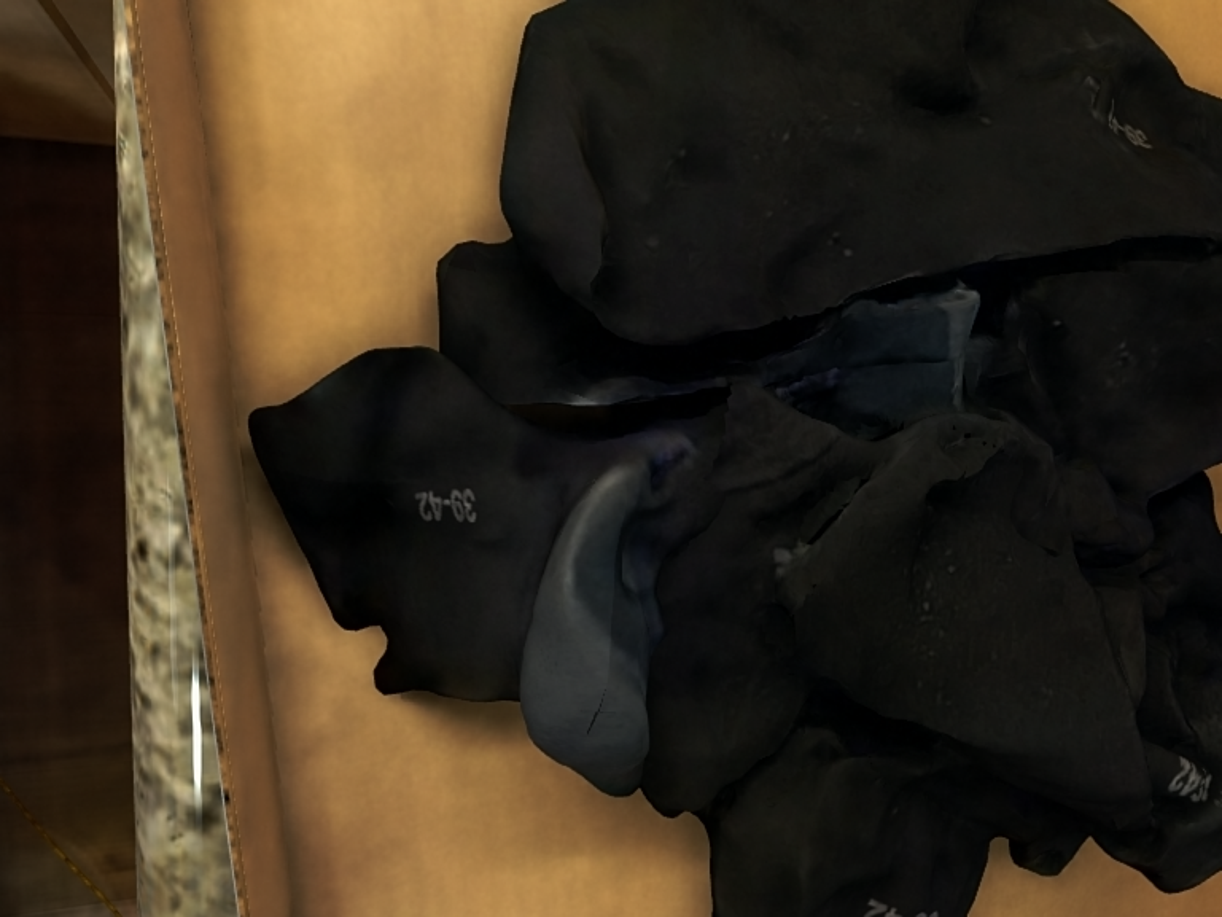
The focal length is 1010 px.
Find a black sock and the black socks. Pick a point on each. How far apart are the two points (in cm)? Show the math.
Black sock: at (502, 569), depth ≈ 21.3 cm
Black socks: at (949, 690), depth ≈ 23.3 cm
Offset in the image plane ≈ 10.6 cm
Depth offset = 23.3 − 21.3 = 2.0 cm
Distance = √(offset in the image plane² + depth offset²) = √(10.6² + 2.0²) = 10.8 cm
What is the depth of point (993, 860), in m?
0.299
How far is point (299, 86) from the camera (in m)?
0.203
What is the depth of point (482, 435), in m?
0.205
